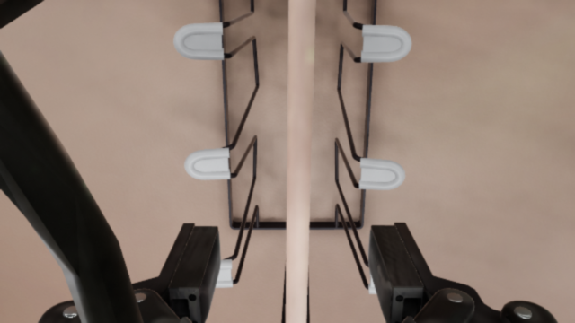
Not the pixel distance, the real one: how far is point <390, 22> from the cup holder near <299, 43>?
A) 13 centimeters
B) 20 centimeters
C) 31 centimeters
B
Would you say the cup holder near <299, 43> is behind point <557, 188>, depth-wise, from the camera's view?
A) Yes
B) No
B
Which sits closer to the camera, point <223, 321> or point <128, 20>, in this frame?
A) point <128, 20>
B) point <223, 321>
A
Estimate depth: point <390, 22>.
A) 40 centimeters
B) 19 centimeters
A
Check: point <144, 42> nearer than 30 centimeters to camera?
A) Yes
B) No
B
